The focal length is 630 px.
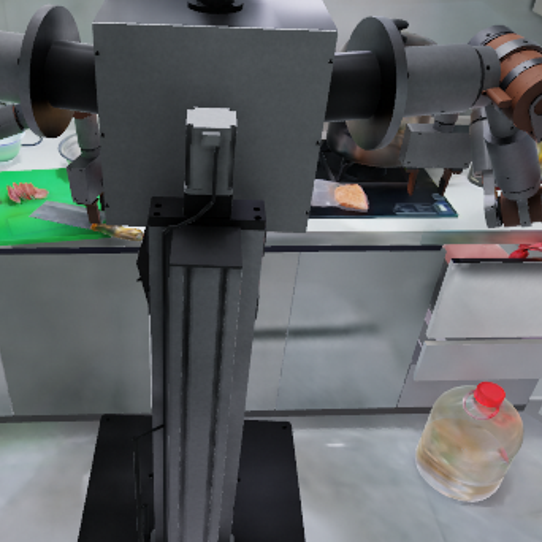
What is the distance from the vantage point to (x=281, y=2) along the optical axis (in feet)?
2.75

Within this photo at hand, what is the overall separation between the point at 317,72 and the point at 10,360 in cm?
129.8

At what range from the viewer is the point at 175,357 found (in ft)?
2.50

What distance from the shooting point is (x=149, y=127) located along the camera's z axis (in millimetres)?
792

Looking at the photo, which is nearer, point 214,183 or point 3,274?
point 214,183

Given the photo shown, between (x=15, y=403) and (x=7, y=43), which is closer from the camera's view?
(x=7, y=43)

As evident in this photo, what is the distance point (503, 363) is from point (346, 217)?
2.169 feet

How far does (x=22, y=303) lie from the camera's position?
1.57 metres

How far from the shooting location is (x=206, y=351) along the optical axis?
0.76 m

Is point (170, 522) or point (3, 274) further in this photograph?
point (3, 274)

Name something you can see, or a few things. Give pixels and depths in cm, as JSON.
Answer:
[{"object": "open drawer", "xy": [496, 284], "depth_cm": 167.9}]

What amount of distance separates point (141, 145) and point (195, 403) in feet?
1.13

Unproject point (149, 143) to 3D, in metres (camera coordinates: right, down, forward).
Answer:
(-0.158, -0.165, 0.805)

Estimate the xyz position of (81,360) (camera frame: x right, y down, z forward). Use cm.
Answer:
(-53.6, 25.4, 172.1)

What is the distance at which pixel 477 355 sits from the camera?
1833mm

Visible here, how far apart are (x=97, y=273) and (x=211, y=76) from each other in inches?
35.72

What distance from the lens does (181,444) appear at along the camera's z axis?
0.88 m

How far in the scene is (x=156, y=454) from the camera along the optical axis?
3.262 feet
